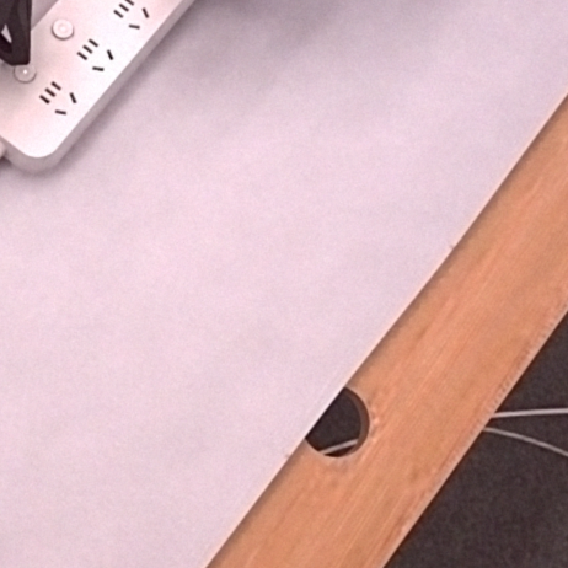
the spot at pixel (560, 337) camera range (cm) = 154.3
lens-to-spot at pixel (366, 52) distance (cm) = 78.7
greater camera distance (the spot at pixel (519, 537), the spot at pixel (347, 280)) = spot at pixel (519, 537)
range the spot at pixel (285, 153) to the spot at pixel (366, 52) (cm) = 10.7
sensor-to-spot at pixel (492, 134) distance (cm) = 79.9
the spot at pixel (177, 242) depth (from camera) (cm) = 71.5
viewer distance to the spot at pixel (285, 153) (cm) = 75.2
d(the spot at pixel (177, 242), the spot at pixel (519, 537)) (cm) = 91.9
